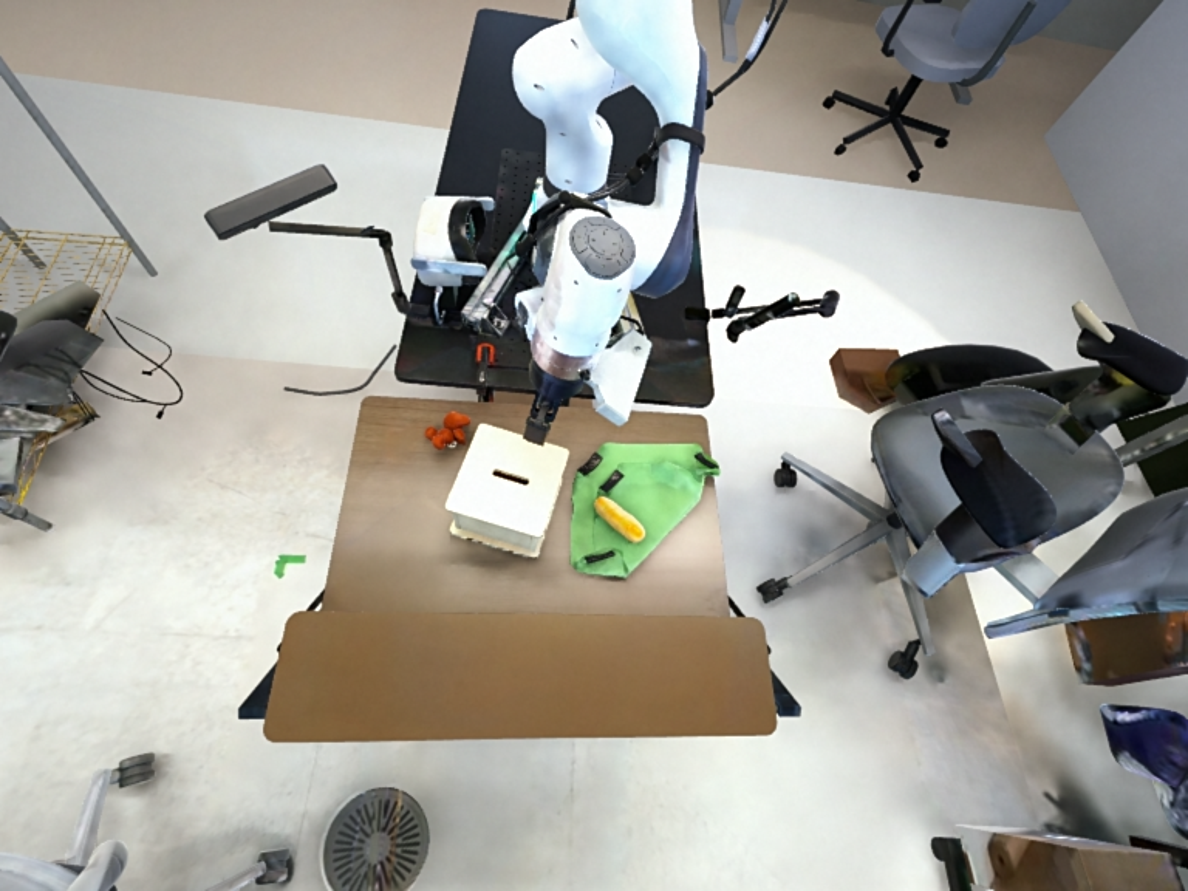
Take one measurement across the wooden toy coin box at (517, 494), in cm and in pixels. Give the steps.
Actual size: about 14.8 cm
Endpoints: (458, 476), (553, 505)
Size in the image = sqrt((553 - 458)^2 + (505 - 476)^2) = 99 px
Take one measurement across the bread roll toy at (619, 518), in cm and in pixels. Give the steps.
Actual size: about 9.9 cm
Endpoints: (595, 500), (643, 537)
Size in the image = sqrt((643 - 595)^2 + (537 - 500)^2) = 61 px
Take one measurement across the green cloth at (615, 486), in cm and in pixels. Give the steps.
Actual size: about 18.8 cm
Endpoints: (587, 460), (666, 535)
Size in the image = sqrt((666 - 587)^2 + (535 - 460)^2) = 109 px
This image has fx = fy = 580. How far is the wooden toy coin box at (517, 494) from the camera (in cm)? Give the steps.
Depth = focal length * actual size / size in the image = 580 * 14.8 / 99 = 86.7 cm
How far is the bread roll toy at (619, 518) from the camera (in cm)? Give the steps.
Depth = focal length * actual size / size in the image = 580 * 9.9 / 61 = 94.1 cm
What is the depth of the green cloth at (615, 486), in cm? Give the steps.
Depth = focal length * actual size / size in the image = 580 * 18.8 / 109 = 100.0 cm
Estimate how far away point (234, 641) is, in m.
1.462
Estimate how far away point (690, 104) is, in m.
0.593
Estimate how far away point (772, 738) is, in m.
1.527
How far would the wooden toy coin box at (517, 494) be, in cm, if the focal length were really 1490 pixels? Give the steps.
Depth = focal length * actual size / size in the image = 1490 * 14.8 / 99 = 222.7 cm
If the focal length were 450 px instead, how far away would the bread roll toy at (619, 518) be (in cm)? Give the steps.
Depth = focal length * actual size / size in the image = 450 * 9.9 / 61 = 73.0 cm
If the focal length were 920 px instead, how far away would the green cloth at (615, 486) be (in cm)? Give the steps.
Depth = focal length * actual size / size in the image = 920 * 18.8 / 109 = 158.7 cm
